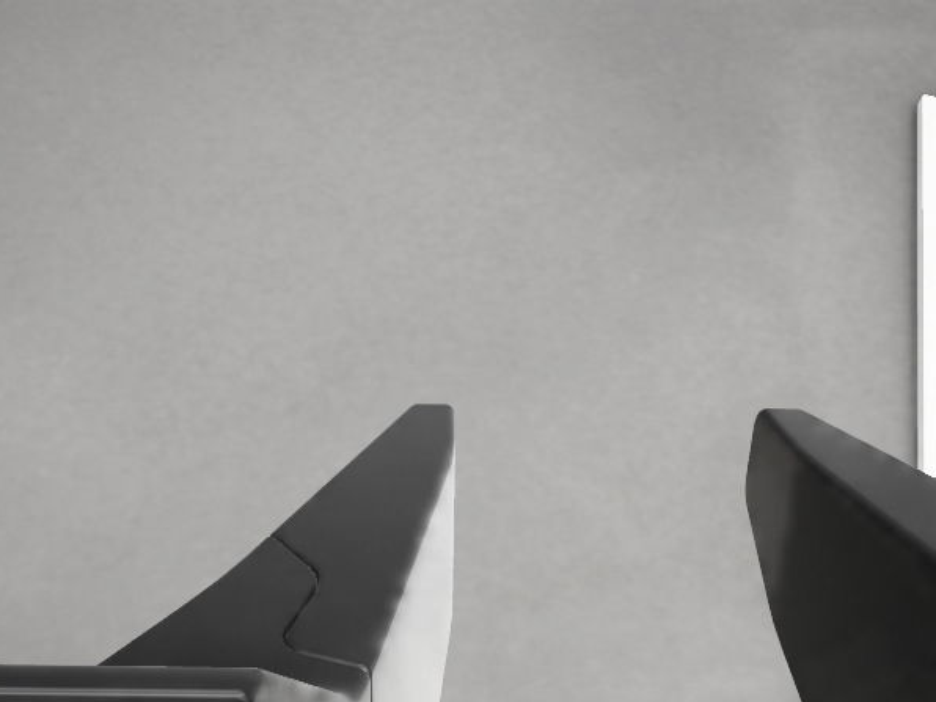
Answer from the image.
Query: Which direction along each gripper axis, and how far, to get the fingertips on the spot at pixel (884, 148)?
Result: Right 16.6 cm / down 6.5 cm / forward 36.7 cm.
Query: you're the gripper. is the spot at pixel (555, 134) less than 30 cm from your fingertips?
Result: No.
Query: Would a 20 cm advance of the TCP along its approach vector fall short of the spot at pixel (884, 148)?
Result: Yes.
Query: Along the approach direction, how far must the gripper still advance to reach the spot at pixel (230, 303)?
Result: 30.8 cm.
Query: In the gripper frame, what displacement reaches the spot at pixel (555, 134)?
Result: Right 2.9 cm / down 6.1 cm / forward 37.1 cm.
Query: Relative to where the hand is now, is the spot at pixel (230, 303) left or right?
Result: Left.
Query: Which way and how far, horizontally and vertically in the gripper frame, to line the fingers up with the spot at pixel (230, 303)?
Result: Left 10.0 cm / down 11.2 cm.
